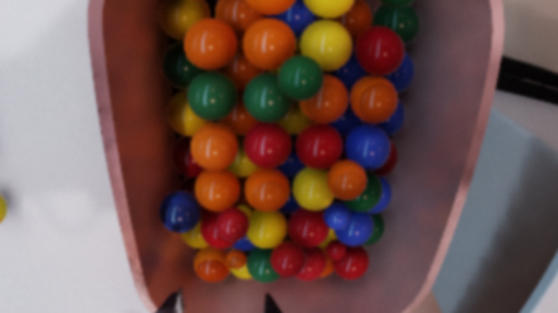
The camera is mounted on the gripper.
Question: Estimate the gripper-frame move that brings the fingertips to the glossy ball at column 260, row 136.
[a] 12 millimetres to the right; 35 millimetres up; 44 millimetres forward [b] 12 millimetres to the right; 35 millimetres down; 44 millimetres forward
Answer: a

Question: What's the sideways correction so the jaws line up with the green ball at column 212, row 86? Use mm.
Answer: 4 millimetres to the left

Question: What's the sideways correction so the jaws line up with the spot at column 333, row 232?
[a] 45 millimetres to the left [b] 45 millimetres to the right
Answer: b

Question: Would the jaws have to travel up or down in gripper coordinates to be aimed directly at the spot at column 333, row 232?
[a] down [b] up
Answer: a

